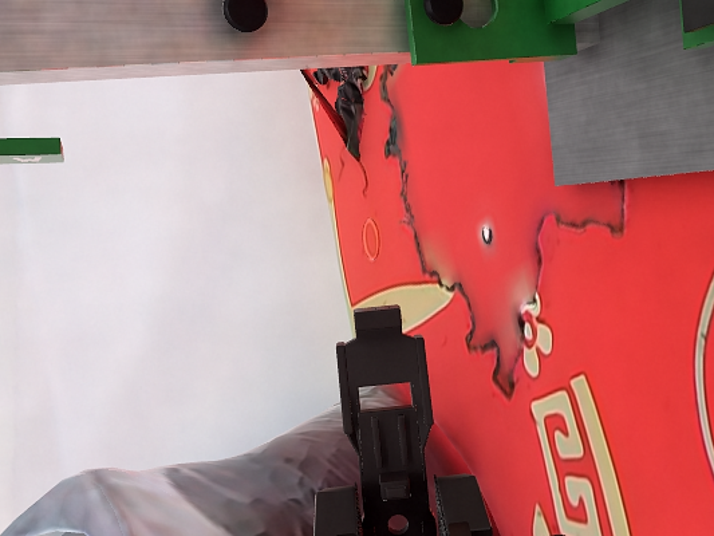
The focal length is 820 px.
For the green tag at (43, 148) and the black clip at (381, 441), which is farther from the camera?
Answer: the green tag
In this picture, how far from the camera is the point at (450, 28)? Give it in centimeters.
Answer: 27.6 cm
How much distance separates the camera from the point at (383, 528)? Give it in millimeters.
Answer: 172 mm
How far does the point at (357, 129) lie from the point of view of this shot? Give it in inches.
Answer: 23.2 in
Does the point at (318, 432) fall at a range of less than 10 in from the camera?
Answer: no
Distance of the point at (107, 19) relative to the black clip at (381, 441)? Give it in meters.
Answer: 0.157 m
